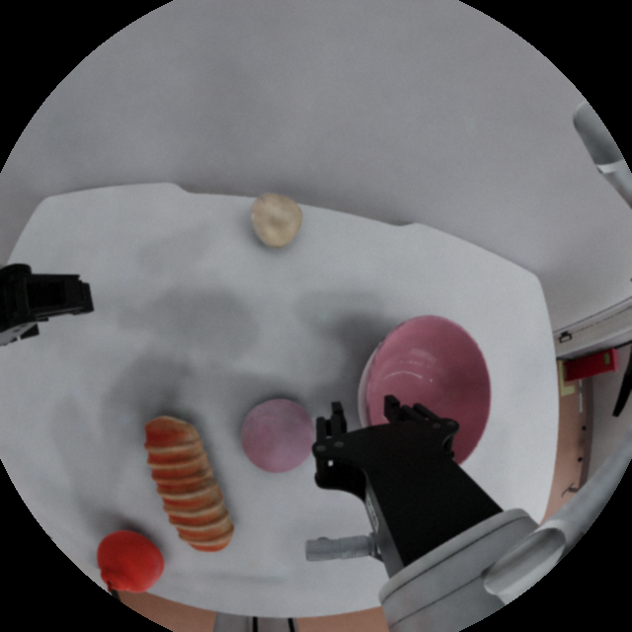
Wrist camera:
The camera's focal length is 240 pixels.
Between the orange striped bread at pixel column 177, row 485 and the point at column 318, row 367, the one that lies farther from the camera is the point at column 318, row 367.
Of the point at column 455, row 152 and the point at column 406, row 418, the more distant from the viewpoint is the point at column 455, row 152.
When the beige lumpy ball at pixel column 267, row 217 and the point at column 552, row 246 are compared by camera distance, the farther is the point at column 552, row 246.
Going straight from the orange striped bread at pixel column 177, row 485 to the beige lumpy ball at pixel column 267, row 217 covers 27.2 cm.
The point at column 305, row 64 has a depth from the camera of 14.0 cm.
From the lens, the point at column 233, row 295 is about 25.0 cm away.
